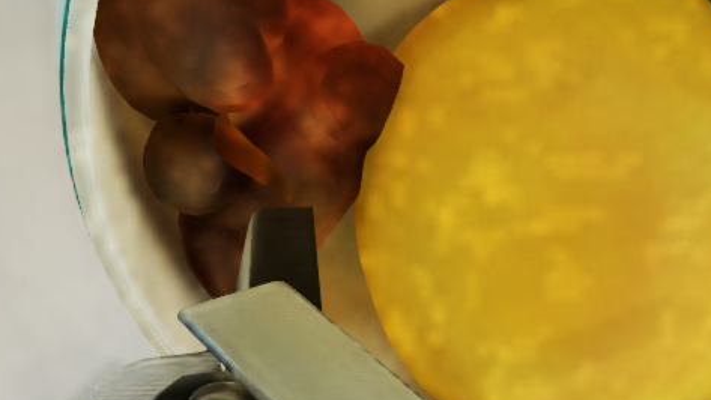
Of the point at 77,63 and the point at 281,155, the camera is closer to the point at 77,63.
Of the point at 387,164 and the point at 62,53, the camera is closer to the point at 62,53.
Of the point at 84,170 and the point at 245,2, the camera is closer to the point at 84,170.
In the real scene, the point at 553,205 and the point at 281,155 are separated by 37 millimetres, point to point.
